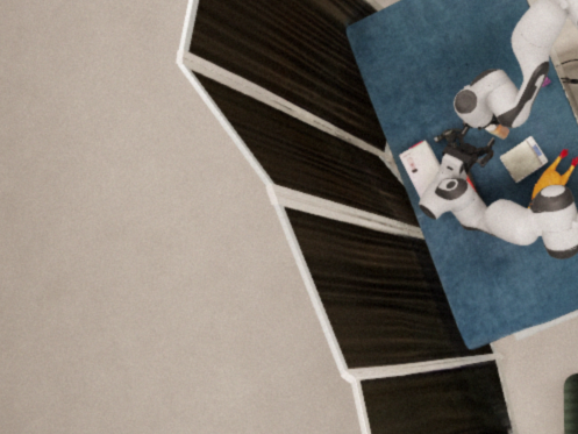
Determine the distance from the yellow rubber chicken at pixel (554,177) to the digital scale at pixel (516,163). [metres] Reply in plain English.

Somewhere around 0.15 m.

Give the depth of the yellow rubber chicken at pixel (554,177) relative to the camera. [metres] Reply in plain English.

3.53 m or so.

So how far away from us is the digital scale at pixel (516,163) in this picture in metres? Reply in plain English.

Roughly 3.62 m from the viewpoint.

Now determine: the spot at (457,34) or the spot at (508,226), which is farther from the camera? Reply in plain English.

Farther: the spot at (457,34)

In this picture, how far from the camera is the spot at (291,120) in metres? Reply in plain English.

Depth: 3.59 m.

